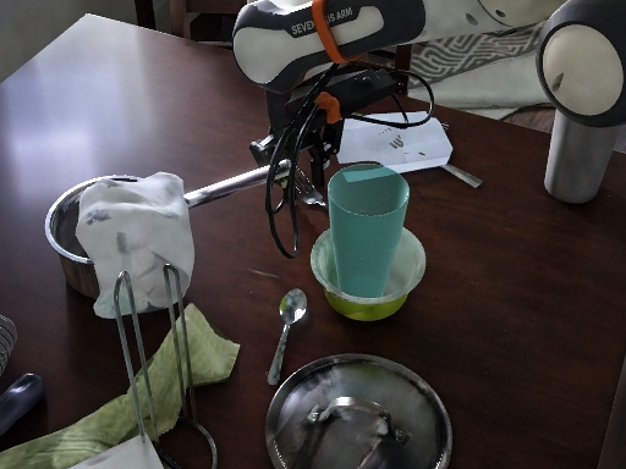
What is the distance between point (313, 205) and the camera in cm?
119.5

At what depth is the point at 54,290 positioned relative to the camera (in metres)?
1.08

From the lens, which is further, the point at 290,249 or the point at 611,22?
the point at 290,249

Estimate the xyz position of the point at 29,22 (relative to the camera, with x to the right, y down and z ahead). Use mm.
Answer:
(-717, -537, 2222)

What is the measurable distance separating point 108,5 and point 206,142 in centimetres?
138.4

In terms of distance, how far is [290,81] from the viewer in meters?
0.92

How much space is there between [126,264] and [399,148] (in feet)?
1.52

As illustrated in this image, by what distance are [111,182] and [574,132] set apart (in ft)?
1.87

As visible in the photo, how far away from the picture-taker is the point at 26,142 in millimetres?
1288

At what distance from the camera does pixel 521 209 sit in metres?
1.19

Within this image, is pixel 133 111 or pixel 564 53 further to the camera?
pixel 133 111

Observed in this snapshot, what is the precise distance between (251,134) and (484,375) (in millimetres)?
512

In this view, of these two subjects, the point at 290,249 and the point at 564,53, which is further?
the point at 290,249

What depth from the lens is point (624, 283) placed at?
1100 mm

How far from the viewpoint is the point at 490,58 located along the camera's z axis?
2.74 meters

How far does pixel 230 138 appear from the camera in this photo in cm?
129.8

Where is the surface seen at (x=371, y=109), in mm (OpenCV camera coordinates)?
(88, -190, 1352)
